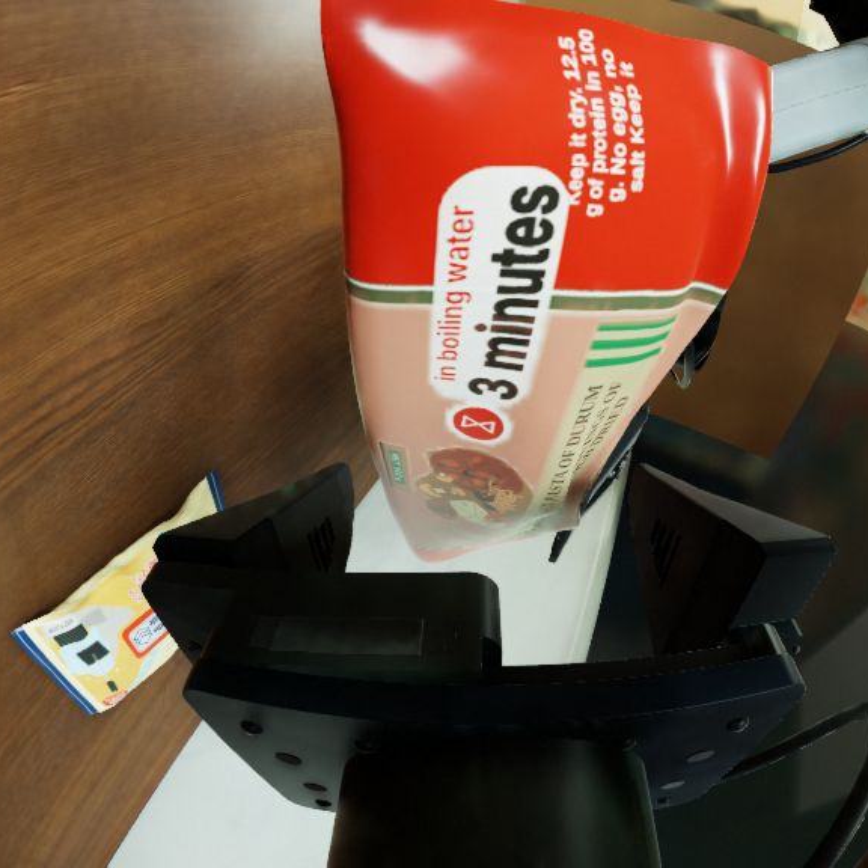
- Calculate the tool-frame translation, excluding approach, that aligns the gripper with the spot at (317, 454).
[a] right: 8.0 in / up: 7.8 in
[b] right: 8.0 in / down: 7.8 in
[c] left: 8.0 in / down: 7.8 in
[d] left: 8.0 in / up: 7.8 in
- c
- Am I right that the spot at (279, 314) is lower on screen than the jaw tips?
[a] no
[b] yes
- a
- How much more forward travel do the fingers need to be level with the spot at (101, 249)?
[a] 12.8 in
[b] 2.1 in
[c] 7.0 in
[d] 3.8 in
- d
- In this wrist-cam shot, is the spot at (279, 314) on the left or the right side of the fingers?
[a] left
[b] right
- a
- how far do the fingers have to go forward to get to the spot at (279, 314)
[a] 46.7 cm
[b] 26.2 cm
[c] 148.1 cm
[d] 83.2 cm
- b
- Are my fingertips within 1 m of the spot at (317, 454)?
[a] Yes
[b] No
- a
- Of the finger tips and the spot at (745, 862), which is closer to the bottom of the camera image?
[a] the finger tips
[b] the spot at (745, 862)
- b
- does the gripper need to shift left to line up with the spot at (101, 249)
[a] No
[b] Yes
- b
